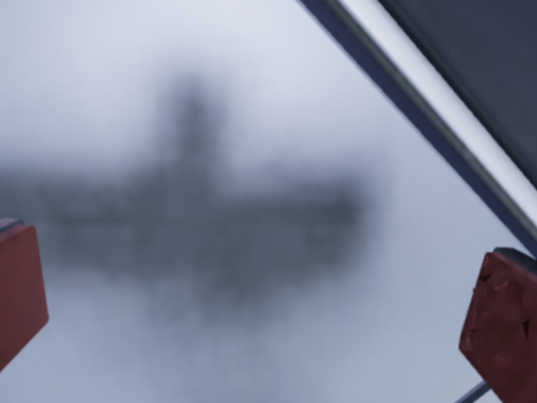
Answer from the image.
pixel <448, 154> horizontal side vs hand: right
pixel <29, 48> horizontal side vs hand: left
pixel <182, 44> horizontal side vs hand: left
depth at pixel <182, 44>: 13.4 centimetres
forward distance from fingertips along the gripper's pointing direction to pixel <29, 48>: 7.4 centimetres
pixel <182, 44> vert. offset from the gripper's centerline, wrist cam: 5.3 centimetres up
pixel <448, 154> vertical misalignment, end effector frame: 1.3 centimetres up
